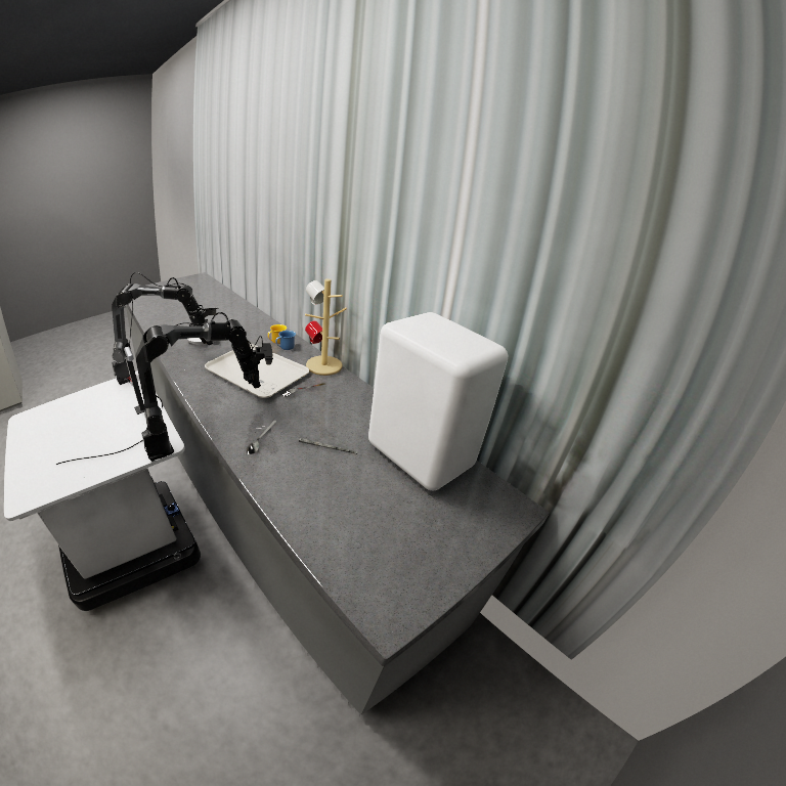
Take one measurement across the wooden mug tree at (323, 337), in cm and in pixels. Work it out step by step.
Physical size ≈ 38.7 cm
Edges: (321, 375), (328, 278)
Apparent size = √((328 - 321)² + (375 - 278)²) = 97 px
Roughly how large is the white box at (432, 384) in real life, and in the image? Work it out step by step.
Physical size ≈ 44.3 cm
Edges: (406, 472), (451, 321)
Apparent size = √((451 - 406)² + (472 - 321)²) = 158 px
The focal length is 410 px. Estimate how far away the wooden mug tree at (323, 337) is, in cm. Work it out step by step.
Depth = focal length × physical size / apparent size = 410 × 38.7 / 97 = 163.6 cm
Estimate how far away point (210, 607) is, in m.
1.590
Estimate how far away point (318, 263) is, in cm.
166.5
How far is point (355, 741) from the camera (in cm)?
114.1
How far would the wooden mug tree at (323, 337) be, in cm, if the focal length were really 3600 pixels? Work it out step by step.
Depth = focal length × physical size / apparent size = 3600 × 38.7 / 97 = 1436.3 cm
